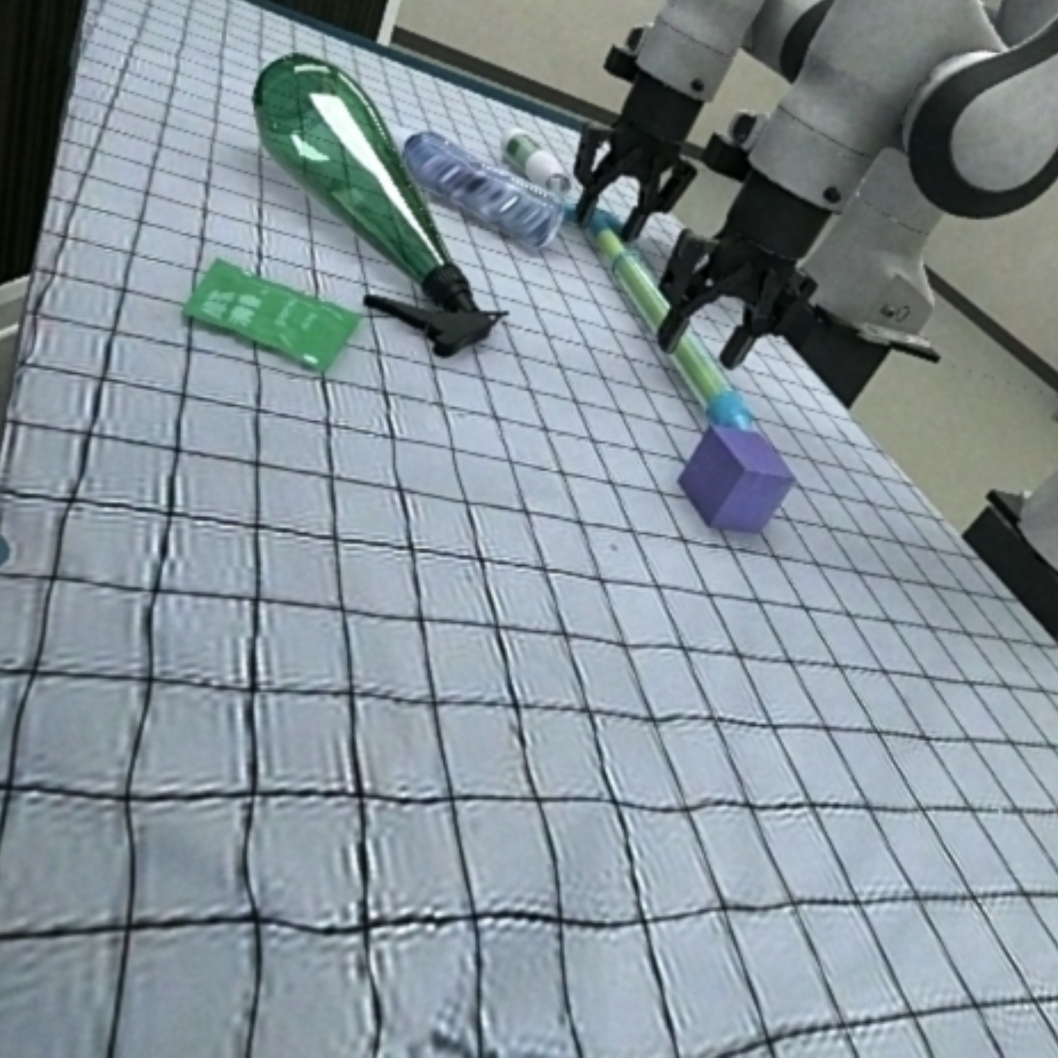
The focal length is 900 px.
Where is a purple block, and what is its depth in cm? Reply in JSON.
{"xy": [734, 485], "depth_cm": 60.0}
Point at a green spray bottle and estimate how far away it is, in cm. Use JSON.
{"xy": [298, 87], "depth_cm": 71.9}
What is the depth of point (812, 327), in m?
1.164
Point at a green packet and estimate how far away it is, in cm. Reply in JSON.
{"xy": [243, 309], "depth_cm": 56.5}
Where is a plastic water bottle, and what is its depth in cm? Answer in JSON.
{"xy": [497, 195], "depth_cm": 87.2}
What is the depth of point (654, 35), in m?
0.875
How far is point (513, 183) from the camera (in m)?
0.874
